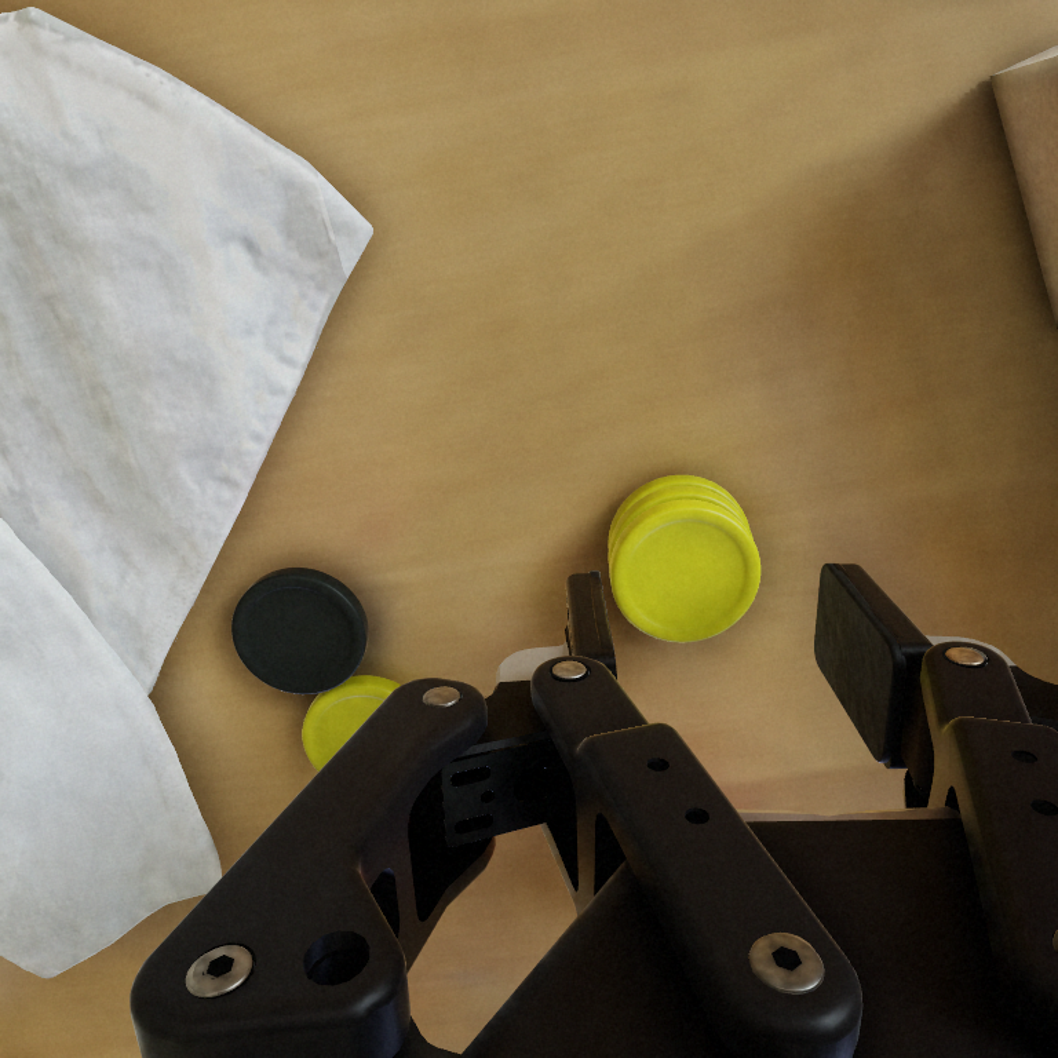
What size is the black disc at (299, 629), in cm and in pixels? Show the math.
Physical span ≈ 3.2 cm
Edges: (253, 583), (348, 678)
Apparent span = √((348 - 253)² + (678 - 583)²) = 134 px
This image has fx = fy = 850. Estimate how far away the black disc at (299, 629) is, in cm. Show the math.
Depth = focal length · physical span / apparent span = 850 · 3.2 / 134 = 20.3 cm
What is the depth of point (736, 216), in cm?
17.2
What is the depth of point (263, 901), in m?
0.083
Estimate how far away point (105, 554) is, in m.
0.188
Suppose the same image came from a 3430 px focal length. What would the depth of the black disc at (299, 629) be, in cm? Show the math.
Depth = focal length · physical span / apparent span = 3430 · 3.2 / 134 = 81.9 cm
